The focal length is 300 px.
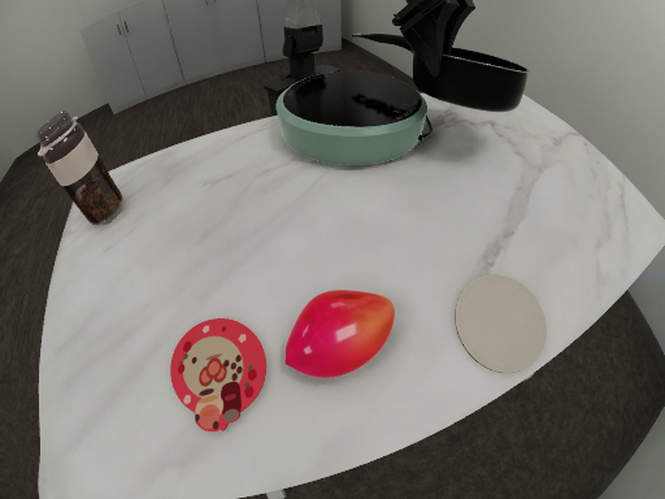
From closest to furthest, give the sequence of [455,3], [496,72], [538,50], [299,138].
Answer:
[455,3] → [496,72] → [299,138] → [538,50]

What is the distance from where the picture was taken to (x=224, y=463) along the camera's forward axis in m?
0.221

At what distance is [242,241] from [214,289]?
7.5 cm

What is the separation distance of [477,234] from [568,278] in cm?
15.2

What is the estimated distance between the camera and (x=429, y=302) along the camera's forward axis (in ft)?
1.043

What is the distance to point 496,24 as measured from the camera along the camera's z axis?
3.984 ft

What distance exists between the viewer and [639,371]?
783mm

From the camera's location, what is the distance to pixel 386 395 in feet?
0.855

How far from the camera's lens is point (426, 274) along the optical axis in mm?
339

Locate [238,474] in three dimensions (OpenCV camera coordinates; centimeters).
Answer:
(-8.8, 21.2, 21.5)

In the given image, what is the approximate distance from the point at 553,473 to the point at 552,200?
1.010 meters

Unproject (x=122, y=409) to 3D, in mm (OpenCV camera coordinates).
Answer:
(-236, 181, 244)

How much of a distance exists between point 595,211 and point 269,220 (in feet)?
1.873

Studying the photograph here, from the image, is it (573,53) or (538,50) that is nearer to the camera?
(573,53)

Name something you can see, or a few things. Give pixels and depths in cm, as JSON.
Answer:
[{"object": "red round coaster", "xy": [207, 383], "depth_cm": 26.6}, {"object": "induction cooker", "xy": [363, 135], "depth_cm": 40.3}, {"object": "black cooking pan", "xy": [464, 76], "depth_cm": 33.3}, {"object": "clear bottle", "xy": [64, 159], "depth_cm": 29.6}]

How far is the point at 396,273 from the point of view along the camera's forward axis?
0.342 meters

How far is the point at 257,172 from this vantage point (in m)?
0.461

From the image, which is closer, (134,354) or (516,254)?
(134,354)
